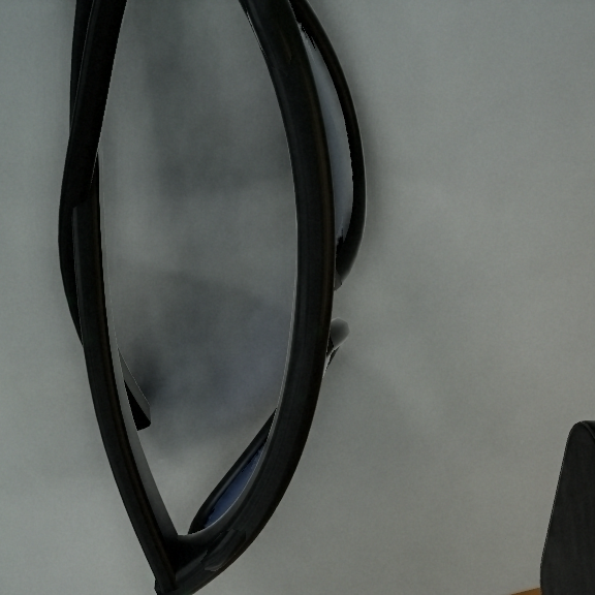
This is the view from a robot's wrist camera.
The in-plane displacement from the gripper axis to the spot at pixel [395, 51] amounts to 4.0 centimeters to the right and 1.7 centimeters up.
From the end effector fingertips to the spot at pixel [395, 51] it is 11.2 centimeters.
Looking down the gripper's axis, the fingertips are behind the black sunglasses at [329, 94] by 8.6 centimeters.
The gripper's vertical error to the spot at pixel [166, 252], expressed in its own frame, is 2.5 centimeters down.
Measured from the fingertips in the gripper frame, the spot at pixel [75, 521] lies 2.7 centimeters to the left, 9.5 centimeters down and 9.9 centimeters forward.
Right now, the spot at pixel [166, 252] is 10.5 centimeters from the gripper tips.
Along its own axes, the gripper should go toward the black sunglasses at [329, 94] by 2.6 centimeters to the right and 1.3 centimeters up.
